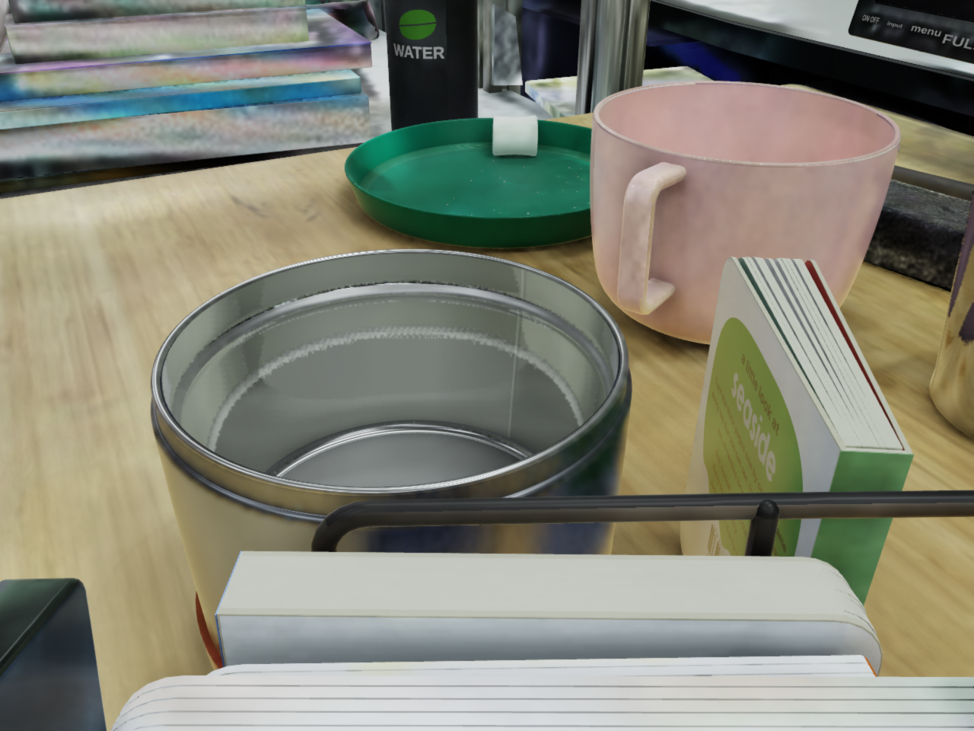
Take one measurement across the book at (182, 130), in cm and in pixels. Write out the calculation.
Actual span ≈ 3.7 cm
Edge pixels: (181, 111), (186, 160)
Span in the image = √((186 − 181)² + (160 − 111)²) = 49 px
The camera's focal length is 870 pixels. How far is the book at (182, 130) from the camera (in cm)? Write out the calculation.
Depth = focal length × actual span ÷ span in the image = 870 × 3.7 ÷ 49 = 65.7 cm
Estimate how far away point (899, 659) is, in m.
0.24
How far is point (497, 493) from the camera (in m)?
0.17
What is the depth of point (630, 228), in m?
0.32
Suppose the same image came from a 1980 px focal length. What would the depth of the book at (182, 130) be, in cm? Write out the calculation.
Depth = focal length × actual span ÷ span in the image = 1980 × 3.7 ÷ 49 = 149.5 cm
